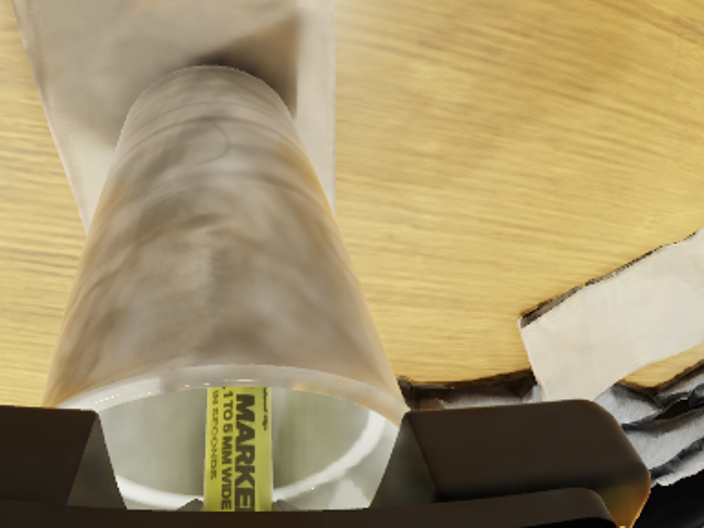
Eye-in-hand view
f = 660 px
Q1. How far away from the viewer does the surface at (571, 46) sit?
A) 2.6 cm
B) 24.2 cm
C) 11.5 cm
D) 5.5 cm
A1. B

Q2. Which is more close to camera, the surface at (226, 329) or the surface at (633, 180)?
A) the surface at (226, 329)
B) the surface at (633, 180)
A2. A

Q3. is the surface at (505, 323) closer than 50 cm to the camera
A) No
B) Yes
A3. B

Q4. What's the range from the camera to the surface at (543, 43)?
A) 23.9 cm
B) 70.5 cm
C) 49.2 cm
D) 34.3 cm
A4. A

Q5. What's the depth of the surface at (222, 395) in this frame?
A) 7.7 cm
B) 16.2 cm
A5. B

Q6. The surface at (228, 151) is how far from the camera?
A) 7.7 cm
B) 16.4 cm
A6. B

